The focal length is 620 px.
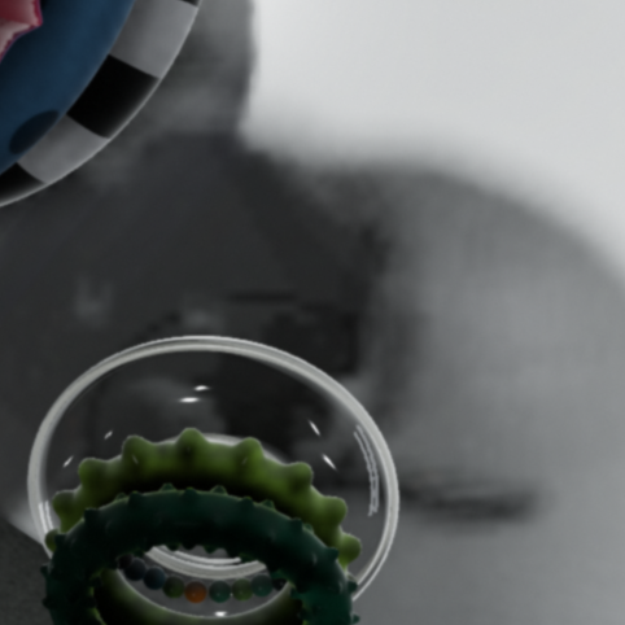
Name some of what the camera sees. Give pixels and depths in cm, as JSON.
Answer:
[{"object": "green ring", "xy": [320, 576], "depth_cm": 10.2}]

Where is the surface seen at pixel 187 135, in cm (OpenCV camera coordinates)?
(-2.4, -3.4, 11.6)

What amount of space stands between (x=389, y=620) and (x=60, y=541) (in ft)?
0.354

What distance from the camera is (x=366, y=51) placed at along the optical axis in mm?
112

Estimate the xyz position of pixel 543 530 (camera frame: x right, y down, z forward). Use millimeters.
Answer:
(65, 60, 158)

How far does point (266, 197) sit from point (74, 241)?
0.041m

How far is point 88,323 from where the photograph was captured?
12.9 centimetres

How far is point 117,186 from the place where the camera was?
0.119m

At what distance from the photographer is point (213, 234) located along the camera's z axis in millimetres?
124

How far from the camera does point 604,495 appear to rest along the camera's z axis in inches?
6.10

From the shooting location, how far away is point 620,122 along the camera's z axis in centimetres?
11.9

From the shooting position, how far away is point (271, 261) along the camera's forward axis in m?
0.126

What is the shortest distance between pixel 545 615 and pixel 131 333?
151 millimetres

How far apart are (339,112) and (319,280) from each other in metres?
0.035

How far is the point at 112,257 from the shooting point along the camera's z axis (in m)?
0.124
